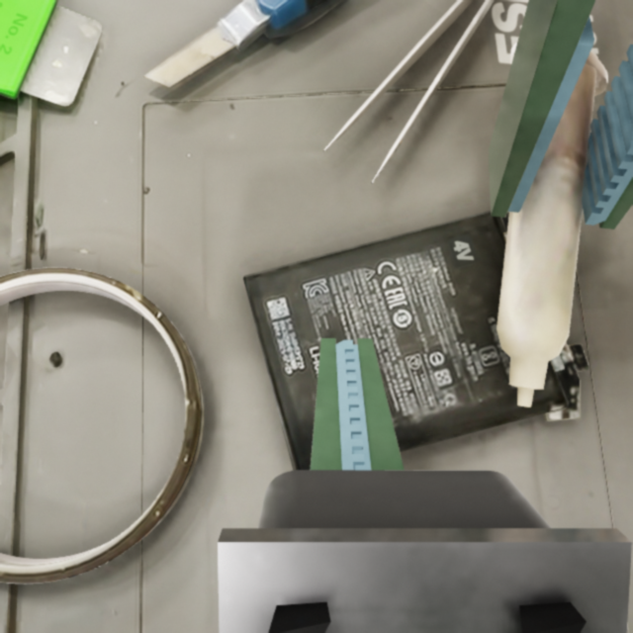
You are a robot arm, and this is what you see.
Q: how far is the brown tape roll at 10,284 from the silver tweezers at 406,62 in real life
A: Approximately 14.2 cm.
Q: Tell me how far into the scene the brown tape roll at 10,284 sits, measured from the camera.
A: 17.5 cm or so.
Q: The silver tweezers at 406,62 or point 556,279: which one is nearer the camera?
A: Point 556,279, it seems.
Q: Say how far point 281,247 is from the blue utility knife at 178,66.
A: Roughly 6.9 cm in a straight line.
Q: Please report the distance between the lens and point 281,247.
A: Roughly 19.5 cm from the viewpoint.
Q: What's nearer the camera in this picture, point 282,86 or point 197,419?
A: Point 197,419, it seems.
